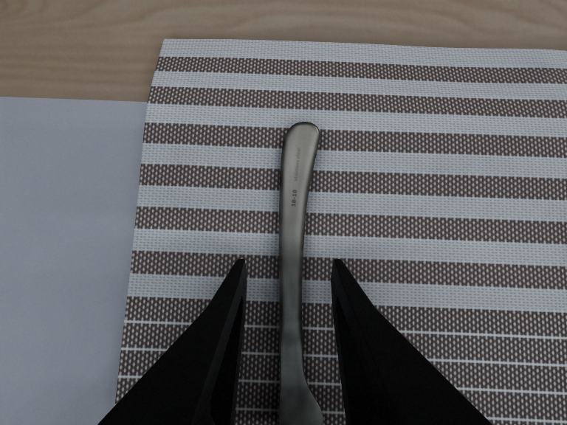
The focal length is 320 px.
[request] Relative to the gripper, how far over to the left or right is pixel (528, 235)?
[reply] Right by 0.12m
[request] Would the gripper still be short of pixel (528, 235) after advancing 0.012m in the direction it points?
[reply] Yes
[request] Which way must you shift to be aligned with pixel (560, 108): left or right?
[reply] Right
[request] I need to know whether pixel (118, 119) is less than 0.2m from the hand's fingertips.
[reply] Yes
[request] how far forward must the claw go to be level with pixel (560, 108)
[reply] 0.08m
